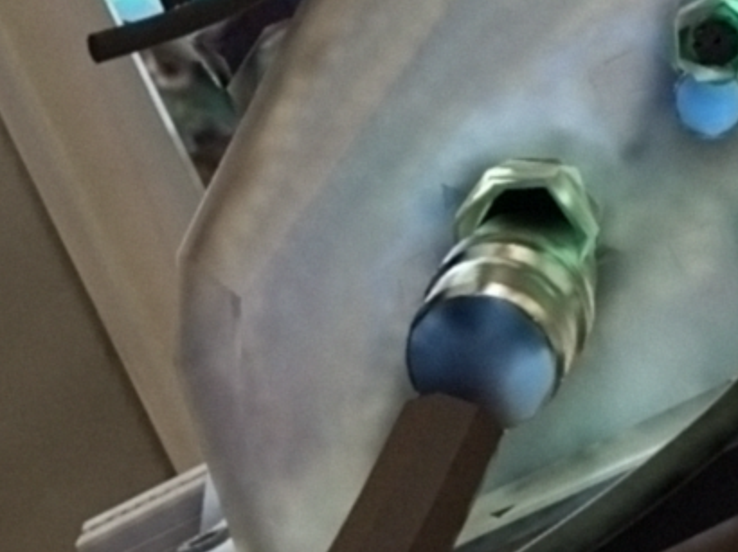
Prompt: how much further is pixel (121, 254) than pixel (285, 256) from the cam
Tell me briefly.
Response: Approximately 1513 millimeters.

Prompt: how much further is pixel (36, 164) than pixel (427, 299) from the cam
Tell me briefly.
Response: Approximately 1555 millimeters.

Prompt: I need the actual distance from pixel (285, 256) to pixel (72, 196), not the on-screen one. Tell me briefly.
Response: 1514 millimeters

